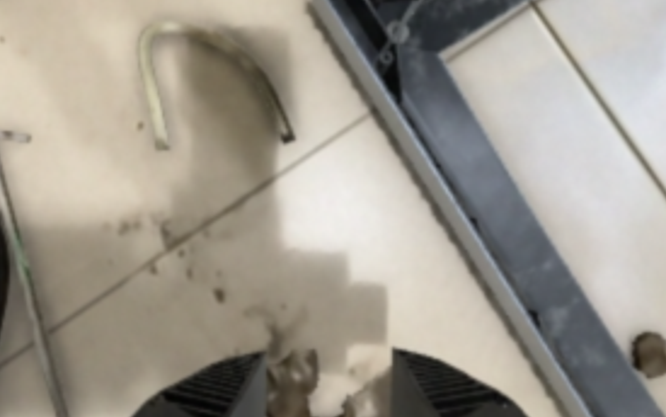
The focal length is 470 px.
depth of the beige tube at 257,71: 23.2cm
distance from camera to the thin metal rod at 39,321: 23.2cm
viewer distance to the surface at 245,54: 23.1cm
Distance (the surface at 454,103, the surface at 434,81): 1.5cm
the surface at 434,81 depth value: 23.8cm
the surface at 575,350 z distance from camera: 25.6cm
